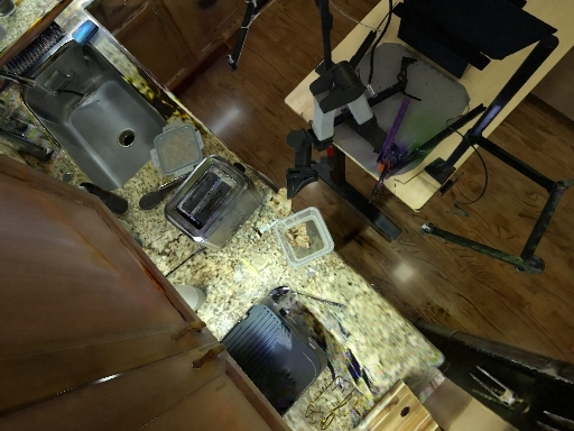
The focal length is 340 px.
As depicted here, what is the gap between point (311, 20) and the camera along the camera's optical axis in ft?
8.13

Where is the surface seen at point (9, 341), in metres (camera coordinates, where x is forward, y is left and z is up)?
(0.295, 0.238, -0.108)

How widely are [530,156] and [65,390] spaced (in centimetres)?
244.6

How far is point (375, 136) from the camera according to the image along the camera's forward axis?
1.27 m

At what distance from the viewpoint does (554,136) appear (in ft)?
6.73

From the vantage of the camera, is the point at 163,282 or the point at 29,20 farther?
the point at 29,20

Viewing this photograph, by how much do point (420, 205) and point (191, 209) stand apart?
79.4cm

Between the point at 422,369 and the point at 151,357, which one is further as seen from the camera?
the point at 422,369

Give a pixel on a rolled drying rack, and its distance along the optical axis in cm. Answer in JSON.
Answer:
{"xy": [48, 35], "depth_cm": 155.8}

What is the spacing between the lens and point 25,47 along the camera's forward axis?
5.126 ft

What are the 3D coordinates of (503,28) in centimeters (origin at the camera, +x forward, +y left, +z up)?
(100.6, -63.4, 54.5)

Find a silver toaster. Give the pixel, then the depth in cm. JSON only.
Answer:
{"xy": [207, 195], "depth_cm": 108.2}

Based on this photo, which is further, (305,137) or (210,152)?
(210,152)

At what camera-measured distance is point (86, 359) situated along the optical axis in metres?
0.34

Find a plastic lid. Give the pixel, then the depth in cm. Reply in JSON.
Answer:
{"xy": [192, 146], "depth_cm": 133.9}

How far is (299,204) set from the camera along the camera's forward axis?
7.135 ft

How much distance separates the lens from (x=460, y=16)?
3.559 ft

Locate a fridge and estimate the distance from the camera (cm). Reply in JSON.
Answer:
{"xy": [500, 348], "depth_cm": 89.6}

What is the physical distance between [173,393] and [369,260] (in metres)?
1.73

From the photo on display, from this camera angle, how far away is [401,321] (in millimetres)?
1092

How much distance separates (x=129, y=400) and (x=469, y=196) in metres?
2.12
